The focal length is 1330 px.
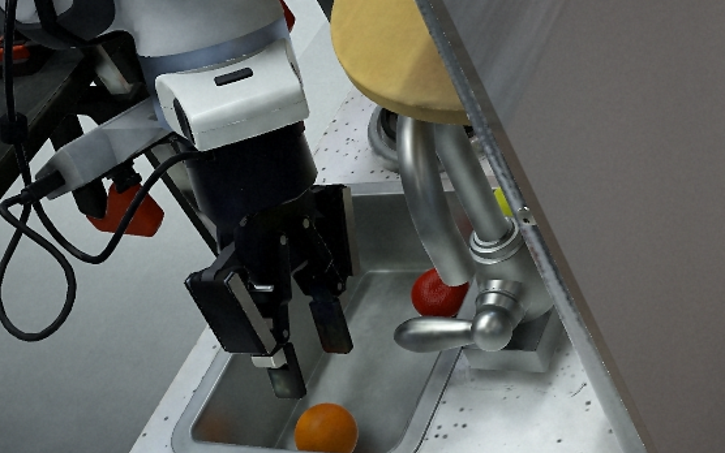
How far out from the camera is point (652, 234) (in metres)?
0.599

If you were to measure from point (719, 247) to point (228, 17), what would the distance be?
0.950 feet

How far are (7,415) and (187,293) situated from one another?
1.038ft

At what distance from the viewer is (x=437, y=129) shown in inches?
27.42

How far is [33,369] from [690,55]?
1.548m

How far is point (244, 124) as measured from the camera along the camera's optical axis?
27.60 inches

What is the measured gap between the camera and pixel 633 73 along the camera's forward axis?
22.90 inches

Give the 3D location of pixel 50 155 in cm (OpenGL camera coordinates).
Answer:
(-58.4, 13.3, -249.5)

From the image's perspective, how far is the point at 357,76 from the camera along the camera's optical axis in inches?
23.81

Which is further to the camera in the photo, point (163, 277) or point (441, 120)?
point (163, 277)

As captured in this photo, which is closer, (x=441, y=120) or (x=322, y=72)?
(x=441, y=120)

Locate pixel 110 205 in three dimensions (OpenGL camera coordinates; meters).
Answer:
(-0.210, 0.018, -1.109)

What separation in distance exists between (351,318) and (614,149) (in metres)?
0.442

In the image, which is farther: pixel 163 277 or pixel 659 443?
pixel 163 277

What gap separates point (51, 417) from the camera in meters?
1.903

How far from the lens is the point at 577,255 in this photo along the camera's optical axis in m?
0.532

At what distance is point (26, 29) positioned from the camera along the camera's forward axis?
77.7 cm
